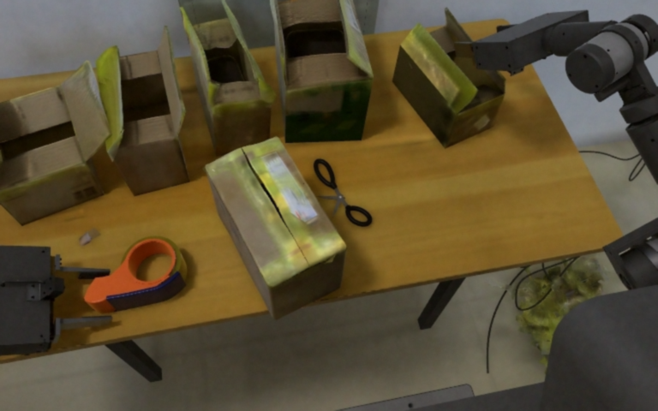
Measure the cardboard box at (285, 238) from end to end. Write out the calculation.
Physical size ~ 27.6 cm
Edges: (238, 148), (318, 299)
Apparent size = sqrt((318 - 238)**2 + (299 - 148)**2) = 171 px
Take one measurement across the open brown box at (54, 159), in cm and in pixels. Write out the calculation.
Physical size ~ 21.5 cm
Edges: (30, 93), (72, 206)
Apparent size = sqrt((72 - 30)**2 + (206 - 93)**2) = 121 px
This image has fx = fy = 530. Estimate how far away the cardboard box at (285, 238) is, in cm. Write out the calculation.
Depth = focal length * physical size / apparent size = 530 * 27.6 / 171 = 85.5 cm
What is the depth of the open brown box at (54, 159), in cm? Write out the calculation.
Depth = focal length * physical size / apparent size = 530 * 21.5 / 121 = 94.2 cm
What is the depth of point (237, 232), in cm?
79.8
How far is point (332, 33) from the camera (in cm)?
105.0
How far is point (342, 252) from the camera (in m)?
0.772
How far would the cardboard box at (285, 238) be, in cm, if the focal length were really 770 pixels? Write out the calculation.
Depth = focal length * physical size / apparent size = 770 * 27.6 / 171 = 124.3 cm
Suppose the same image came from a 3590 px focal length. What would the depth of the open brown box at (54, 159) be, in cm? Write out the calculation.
Depth = focal length * physical size / apparent size = 3590 * 21.5 / 121 = 637.9 cm
